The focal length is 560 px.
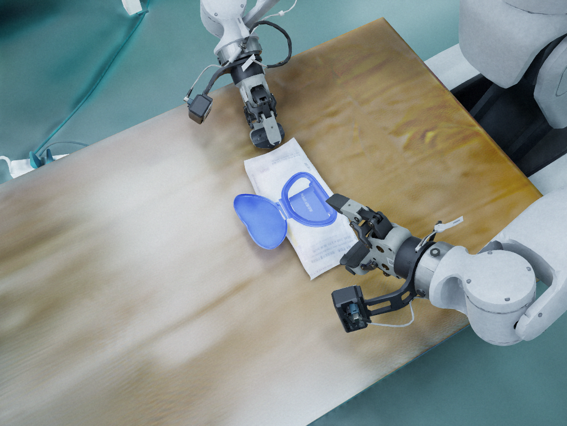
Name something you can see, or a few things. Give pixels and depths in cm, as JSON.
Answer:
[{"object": "white wet wipes pack", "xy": [320, 227], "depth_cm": 89.8}]

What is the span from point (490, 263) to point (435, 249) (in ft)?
0.24

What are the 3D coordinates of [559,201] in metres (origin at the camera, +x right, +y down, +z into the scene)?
(0.320, -0.014, 0.646)

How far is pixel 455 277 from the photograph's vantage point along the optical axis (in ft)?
2.27

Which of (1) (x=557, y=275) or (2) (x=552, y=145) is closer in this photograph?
(1) (x=557, y=275)

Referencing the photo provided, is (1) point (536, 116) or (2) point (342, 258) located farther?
(1) point (536, 116)

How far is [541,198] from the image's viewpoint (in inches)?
26.17

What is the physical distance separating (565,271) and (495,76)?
0.54 metres

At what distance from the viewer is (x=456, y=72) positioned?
1.53m

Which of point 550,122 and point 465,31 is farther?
point 550,122

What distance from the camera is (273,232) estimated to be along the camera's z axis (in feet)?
2.91

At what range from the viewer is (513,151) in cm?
141.9

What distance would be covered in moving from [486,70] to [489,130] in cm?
48.2

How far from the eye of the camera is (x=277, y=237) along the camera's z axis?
34.75 inches

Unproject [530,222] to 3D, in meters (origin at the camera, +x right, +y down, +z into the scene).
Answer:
(0.287, 0.011, 0.647)

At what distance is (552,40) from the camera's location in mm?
913

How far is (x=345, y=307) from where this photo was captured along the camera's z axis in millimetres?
701

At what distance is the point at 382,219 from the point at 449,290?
120 millimetres
